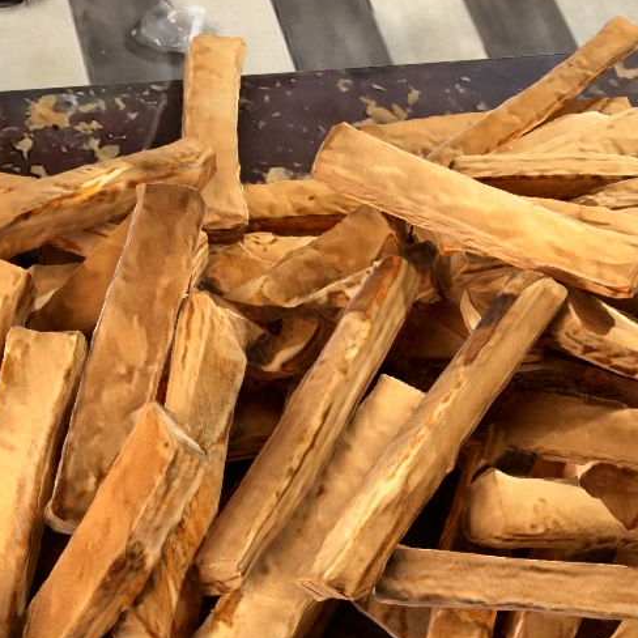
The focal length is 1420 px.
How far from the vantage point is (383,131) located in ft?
2.939

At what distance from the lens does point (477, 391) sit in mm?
664

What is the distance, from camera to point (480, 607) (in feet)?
2.134

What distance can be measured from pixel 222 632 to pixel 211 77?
383 millimetres

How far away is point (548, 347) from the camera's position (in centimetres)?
75.8

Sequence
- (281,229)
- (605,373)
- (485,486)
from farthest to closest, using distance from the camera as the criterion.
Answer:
(281,229) → (605,373) → (485,486)

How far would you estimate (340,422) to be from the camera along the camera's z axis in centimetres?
68.0

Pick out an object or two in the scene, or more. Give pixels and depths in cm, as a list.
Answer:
- brown stick [493,586]: 65.0 cm

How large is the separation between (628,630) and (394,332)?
0.593 feet

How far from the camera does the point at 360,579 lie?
62.8 cm

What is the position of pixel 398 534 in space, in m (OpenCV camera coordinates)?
(0.036, 0.098, 0.643)

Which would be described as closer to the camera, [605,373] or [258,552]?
[258,552]

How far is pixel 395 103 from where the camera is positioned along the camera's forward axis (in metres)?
0.937

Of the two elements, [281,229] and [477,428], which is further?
[281,229]

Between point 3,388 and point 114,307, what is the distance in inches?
2.59

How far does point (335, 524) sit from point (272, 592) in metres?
0.044

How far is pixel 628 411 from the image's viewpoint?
0.707 metres

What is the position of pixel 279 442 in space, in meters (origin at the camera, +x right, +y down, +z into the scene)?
(-0.019, 0.059, 0.680)
